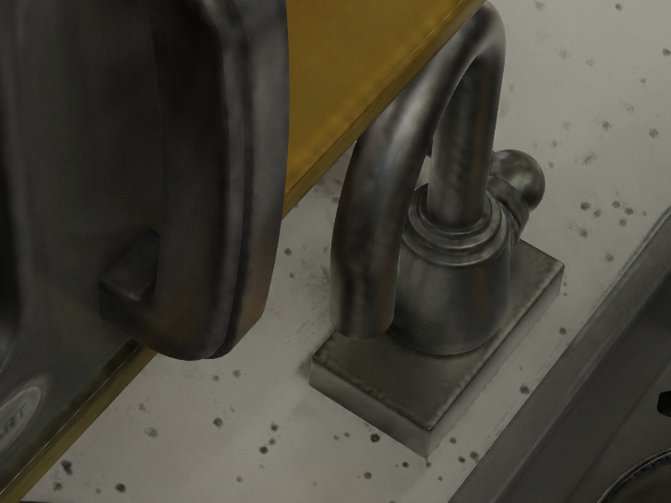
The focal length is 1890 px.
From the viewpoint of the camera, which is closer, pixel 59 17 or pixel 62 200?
pixel 59 17

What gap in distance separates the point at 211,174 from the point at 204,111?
1.5 centimetres

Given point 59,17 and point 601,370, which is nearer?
point 59,17

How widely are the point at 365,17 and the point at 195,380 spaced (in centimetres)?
25.4

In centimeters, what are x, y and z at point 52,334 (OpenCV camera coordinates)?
(-5.2, 1.5, 34.9)

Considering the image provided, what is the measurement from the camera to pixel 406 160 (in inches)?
19.81

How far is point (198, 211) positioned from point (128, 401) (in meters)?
0.359

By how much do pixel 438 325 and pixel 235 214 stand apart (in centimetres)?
34.1

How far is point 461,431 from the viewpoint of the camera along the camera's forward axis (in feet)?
2.184

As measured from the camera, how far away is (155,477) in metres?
0.647

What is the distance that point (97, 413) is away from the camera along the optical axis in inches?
15.16

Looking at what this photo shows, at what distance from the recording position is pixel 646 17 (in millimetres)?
791

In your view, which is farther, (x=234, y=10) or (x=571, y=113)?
(x=571, y=113)

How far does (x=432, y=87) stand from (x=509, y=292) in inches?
6.74

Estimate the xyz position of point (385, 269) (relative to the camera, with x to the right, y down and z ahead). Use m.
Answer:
(0.014, 0.005, 0.519)

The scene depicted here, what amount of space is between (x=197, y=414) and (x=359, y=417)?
0.186 ft

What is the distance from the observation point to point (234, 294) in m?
0.333

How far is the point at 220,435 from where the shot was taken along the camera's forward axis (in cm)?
65.9

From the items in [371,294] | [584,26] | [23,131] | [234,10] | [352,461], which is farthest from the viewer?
[584,26]

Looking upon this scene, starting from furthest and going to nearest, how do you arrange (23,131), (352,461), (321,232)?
1. (321,232)
2. (352,461)
3. (23,131)

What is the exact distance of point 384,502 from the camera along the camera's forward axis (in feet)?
2.122

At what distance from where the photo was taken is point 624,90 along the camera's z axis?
76.6 centimetres

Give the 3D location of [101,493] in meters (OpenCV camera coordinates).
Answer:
(-0.079, 0.082, 0.642)
